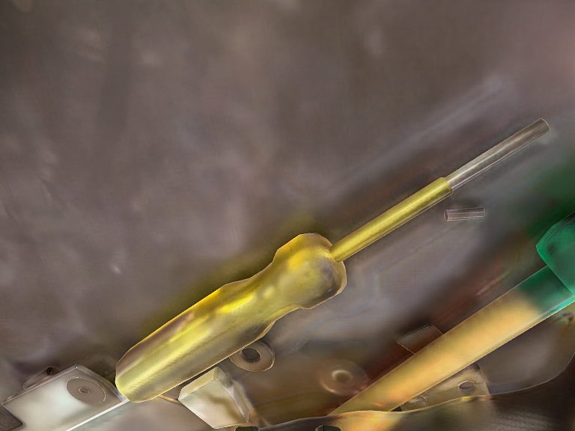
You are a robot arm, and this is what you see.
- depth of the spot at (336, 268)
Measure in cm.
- Around 9.7 centimeters.
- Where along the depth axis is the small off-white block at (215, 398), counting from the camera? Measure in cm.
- The depth is 13.0 centimeters.
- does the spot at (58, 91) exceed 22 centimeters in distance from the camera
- no
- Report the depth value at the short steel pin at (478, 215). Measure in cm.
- Maybe 10.0 centimeters.
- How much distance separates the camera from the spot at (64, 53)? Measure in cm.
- The camera is 9.3 centimeters from the spot at (64, 53).
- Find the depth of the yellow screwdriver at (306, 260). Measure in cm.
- The yellow screwdriver at (306, 260) sits about 9.4 centimeters away.
